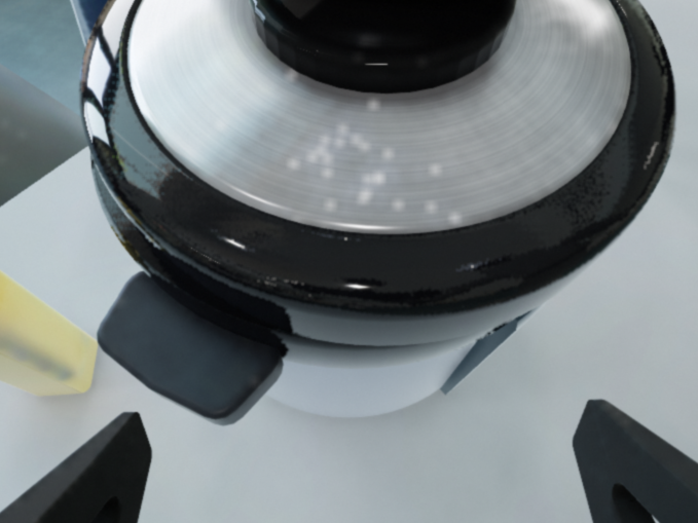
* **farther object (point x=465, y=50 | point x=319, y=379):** point x=319, y=379
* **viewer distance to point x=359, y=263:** 6 inches
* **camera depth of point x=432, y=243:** 6 inches
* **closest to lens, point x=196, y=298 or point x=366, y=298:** point x=366, y=298
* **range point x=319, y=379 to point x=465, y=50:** 7 inches
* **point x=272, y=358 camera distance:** 8 inches
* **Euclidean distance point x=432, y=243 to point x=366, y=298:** 1 inch
